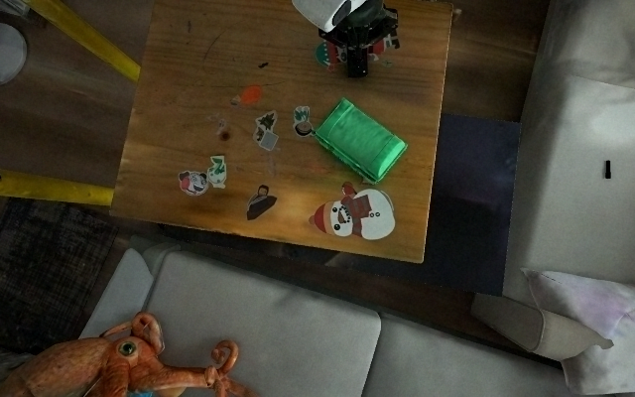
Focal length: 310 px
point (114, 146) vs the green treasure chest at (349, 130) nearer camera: the green treasure chest at (349, 130)
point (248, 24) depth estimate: 62.8 centimeters
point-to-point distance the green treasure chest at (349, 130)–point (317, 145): 11.6 centimeters
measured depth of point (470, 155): 108.3 centimeters
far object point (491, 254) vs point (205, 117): point (491, 254)
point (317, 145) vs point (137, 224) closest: point (317, 145)
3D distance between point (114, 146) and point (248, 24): 138.6 centimeters
